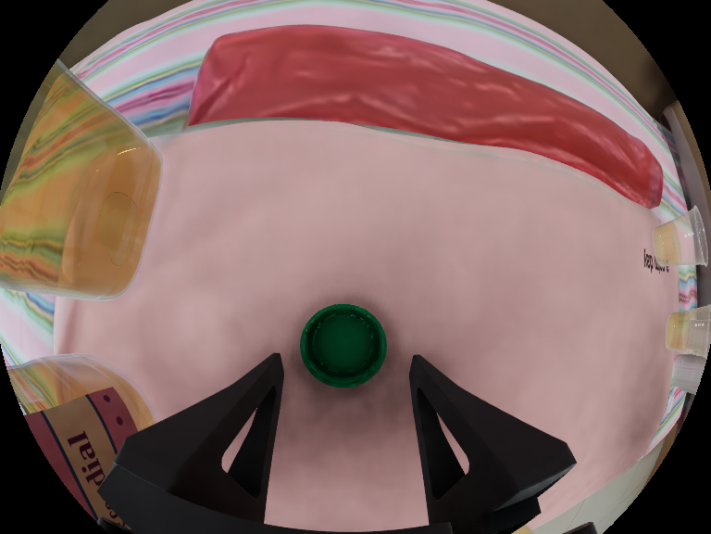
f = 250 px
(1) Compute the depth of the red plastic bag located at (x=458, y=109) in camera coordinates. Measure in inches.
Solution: 5.4
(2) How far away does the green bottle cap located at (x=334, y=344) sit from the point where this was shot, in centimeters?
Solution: 11.9
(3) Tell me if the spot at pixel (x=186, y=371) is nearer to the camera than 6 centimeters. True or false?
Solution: False.
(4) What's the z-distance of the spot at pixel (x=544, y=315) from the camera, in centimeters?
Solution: 13.1
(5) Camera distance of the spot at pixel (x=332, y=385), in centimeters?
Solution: 10.7
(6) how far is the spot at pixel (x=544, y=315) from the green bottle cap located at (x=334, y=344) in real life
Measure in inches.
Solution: 5.4
